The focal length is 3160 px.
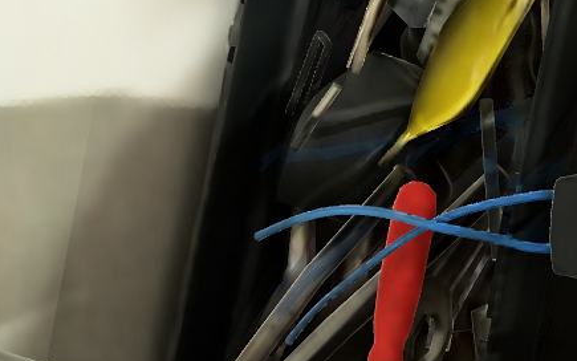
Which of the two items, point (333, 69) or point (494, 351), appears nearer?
point (494, 351)

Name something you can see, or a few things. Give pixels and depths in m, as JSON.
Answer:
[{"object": "red handled screwdriver", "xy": [406, 284], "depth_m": 1.171}]

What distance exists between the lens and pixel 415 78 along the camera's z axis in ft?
3.994

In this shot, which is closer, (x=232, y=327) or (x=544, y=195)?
(x=544, y=195)

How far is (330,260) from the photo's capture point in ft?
3.996

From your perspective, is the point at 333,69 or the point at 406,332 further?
the point at 333,69

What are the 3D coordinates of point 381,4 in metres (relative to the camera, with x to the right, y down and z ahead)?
(0.035, -0.067, 1.197)

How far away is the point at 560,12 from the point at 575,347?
5.00 inches

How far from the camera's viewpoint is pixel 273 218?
126.5 centimetres

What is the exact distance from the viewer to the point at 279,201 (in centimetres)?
125.3

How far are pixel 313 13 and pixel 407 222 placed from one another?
0.158 metres

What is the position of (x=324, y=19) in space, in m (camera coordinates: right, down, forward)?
(0.015, -0.065, 1.278)

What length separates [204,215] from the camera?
124.9 centimetres

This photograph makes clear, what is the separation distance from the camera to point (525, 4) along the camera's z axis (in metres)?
1.185

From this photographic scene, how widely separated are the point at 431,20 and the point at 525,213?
12.1 cm

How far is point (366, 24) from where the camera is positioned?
1.201 metres

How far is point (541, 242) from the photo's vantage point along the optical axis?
1143 mm

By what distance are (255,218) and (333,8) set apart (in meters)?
0.093
